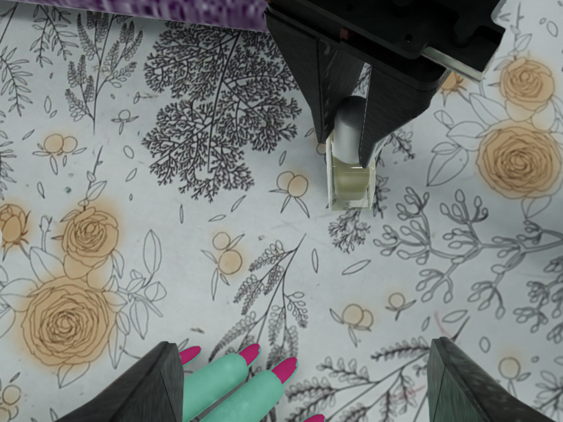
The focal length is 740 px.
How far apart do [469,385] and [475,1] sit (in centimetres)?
13.3

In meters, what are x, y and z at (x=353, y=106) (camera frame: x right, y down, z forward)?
(0.028, -0.041, 0.291)

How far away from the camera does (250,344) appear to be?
0.32 metres

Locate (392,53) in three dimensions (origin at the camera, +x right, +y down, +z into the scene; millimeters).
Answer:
(34, -48, 227)

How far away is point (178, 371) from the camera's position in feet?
0.48

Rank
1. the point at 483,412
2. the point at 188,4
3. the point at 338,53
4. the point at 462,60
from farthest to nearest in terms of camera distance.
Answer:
the point at 188,4, the point at 338,53, the point at 462,60, the point at 483,412

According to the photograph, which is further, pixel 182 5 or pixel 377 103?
pixel 182 5

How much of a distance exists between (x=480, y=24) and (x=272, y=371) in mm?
170

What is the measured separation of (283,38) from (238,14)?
0.12 metres

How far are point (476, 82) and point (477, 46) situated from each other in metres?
0.01

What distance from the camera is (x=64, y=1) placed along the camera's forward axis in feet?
1.20

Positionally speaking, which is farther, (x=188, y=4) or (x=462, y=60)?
(x=188, y=4)

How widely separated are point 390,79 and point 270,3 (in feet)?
0.15

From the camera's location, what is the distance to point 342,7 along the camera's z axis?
8.58 inches

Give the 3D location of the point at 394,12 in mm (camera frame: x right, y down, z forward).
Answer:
(33, -57, 214)

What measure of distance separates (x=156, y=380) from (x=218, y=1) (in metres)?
0.26

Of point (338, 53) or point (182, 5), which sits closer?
point (338, 53)

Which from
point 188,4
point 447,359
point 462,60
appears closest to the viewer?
point 447,359

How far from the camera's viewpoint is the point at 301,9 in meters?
0.23

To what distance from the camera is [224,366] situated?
308 mm

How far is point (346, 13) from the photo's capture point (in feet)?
0.71

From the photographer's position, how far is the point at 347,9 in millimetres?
221

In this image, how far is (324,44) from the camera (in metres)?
0.24
